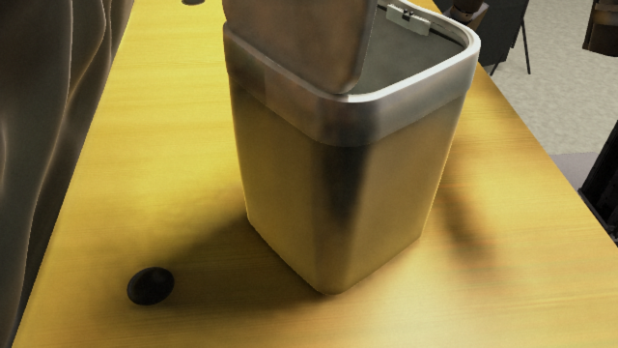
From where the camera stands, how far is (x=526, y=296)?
0.618m

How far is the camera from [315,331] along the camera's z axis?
1.889 feet

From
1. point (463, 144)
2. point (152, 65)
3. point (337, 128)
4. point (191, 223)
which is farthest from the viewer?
point (152, 65)

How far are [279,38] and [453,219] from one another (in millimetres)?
406

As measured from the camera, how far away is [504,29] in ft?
7.580

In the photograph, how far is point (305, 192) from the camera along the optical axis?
509 millimetres

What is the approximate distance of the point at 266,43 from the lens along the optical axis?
46.6 centimetres

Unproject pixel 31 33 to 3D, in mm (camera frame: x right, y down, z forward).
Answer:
(-272, -138, 477)

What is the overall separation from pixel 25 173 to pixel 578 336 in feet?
2.230

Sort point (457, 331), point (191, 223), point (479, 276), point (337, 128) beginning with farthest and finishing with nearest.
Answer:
point (191, 223) → point (479, 276) → point (457, 331) → point (337, 128)

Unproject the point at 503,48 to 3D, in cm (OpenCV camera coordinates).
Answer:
(95.9, -61.6, 239.6)

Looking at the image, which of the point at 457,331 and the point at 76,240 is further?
the point at 76,240

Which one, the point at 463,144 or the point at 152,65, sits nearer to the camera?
the point at 463,144

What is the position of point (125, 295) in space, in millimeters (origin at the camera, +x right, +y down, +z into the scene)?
(-230, 151, 607)

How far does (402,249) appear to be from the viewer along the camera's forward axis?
66.2 centimetres

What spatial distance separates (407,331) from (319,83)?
1.066 feet

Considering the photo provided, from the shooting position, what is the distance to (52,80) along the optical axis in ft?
1.812

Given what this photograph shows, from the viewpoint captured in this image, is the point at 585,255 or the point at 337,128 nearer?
the point at 337,128

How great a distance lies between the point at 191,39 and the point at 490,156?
0.707 meters

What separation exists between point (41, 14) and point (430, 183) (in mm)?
458

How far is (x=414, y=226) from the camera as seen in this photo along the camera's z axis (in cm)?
64.2

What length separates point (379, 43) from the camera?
63.2 centimetres

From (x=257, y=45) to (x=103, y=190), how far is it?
404mm
